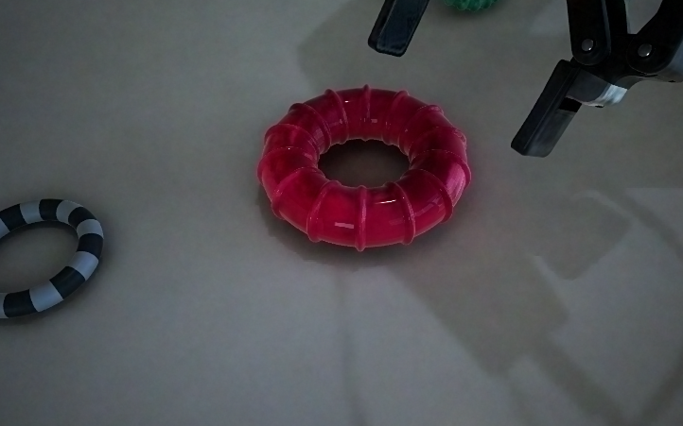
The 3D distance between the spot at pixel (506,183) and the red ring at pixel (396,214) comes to 2.8 in.
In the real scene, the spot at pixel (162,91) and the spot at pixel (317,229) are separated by 5.9 in, point to point.
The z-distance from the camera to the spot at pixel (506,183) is 10.8 in.
